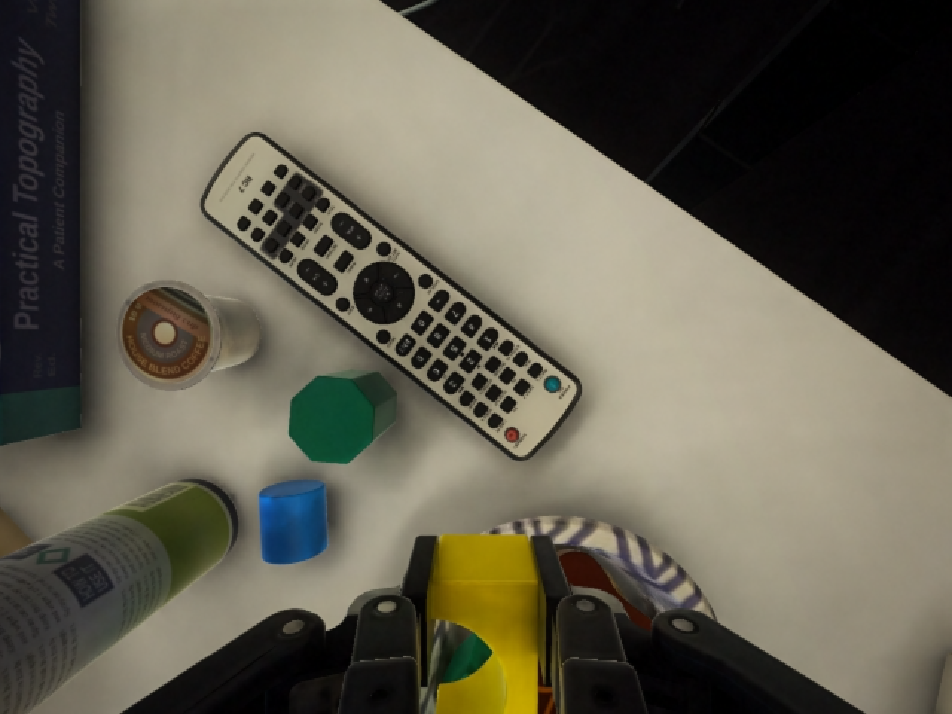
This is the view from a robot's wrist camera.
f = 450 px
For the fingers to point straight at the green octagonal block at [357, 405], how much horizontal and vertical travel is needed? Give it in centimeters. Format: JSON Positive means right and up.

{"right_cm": -5, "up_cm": 4}

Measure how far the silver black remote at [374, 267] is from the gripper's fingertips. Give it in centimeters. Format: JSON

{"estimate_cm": 14}

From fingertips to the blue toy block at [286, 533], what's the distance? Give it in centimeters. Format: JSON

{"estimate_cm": 12}

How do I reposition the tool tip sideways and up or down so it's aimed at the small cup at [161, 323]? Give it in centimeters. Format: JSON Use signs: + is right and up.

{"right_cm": -14, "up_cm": 8}

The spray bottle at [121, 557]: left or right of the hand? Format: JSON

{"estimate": "left"}

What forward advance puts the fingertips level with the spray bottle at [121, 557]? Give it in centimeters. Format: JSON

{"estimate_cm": 3}

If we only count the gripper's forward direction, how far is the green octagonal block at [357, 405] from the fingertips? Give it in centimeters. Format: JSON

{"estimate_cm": 6}

